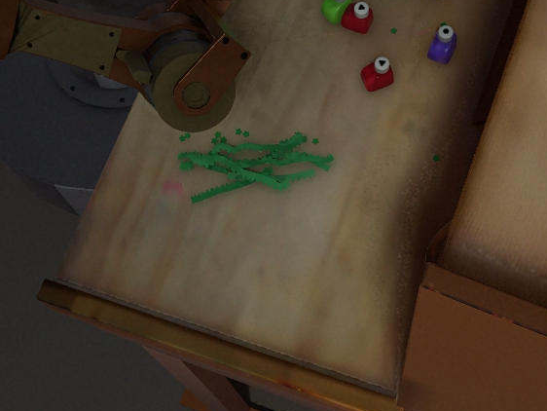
What's the distance to the purple craft punch at pixel <436, 54> from the camera position, in centimeters? Digits only. Answer: 96.9
Not the pixel distance, the real one: how far is the green craft punch at pixel <334, 11> from the green strip at pixel <302, 138>, in centimeters? Digits only. Answer: 14.7
How far is the green strip at pixel <302, 138> from me, looking through this camera, in centimeters? Digits only. Answer: 96.1
what's the real distance the red craft punch at pixel <376, 80> to the spot at <176, 183>
(Unit: centimeters) Digits only. Answer: 23.2
Find the distance between the spot at <176, 183> and the camera. (Unit: centimeters) Digits only. Answer: 96.1
